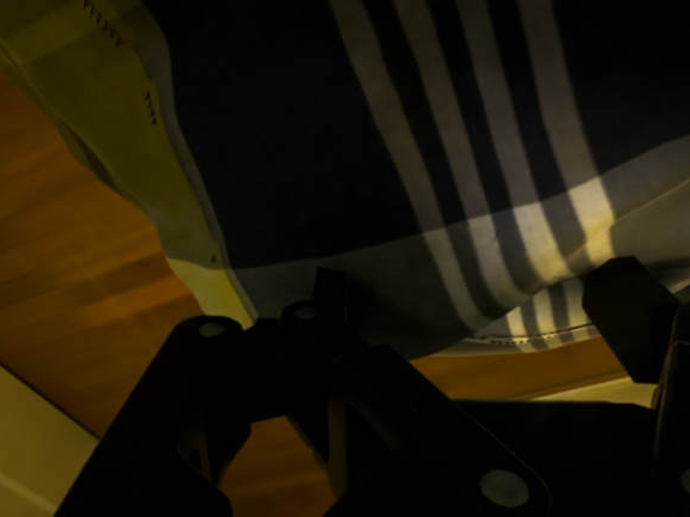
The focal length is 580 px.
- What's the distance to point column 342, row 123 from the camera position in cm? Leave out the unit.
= 11.8
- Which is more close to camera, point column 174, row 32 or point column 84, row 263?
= point column 174, row 32
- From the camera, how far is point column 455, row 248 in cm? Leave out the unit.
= 12.7
